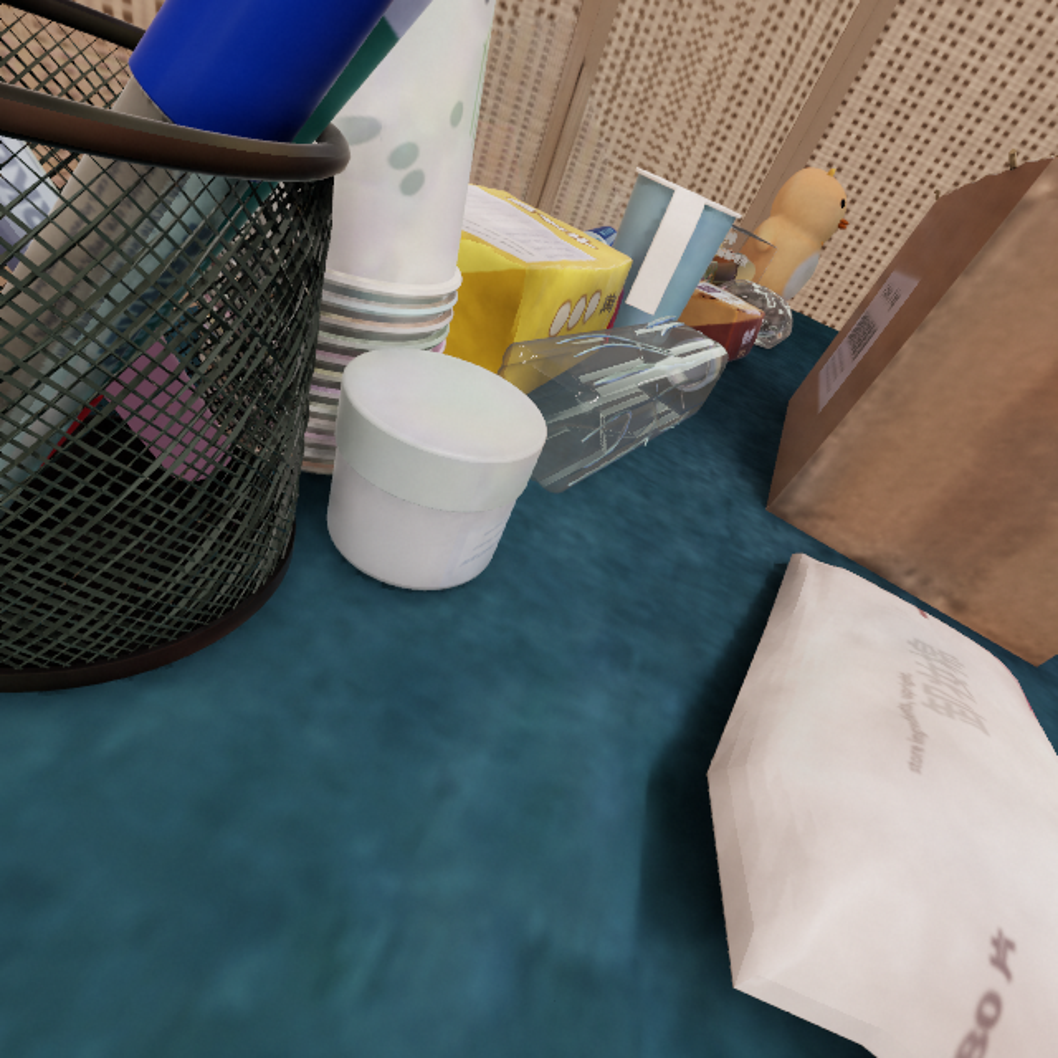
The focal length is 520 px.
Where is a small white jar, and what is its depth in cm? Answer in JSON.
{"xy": [445, 559], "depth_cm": 13.6}
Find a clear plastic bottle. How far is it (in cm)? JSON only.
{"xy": [619, 377], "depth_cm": 19.1}
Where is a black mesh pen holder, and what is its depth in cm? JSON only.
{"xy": [195, 556], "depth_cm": 9.5}
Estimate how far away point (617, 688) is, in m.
0.143
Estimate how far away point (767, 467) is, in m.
0.308
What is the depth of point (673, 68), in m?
0.966
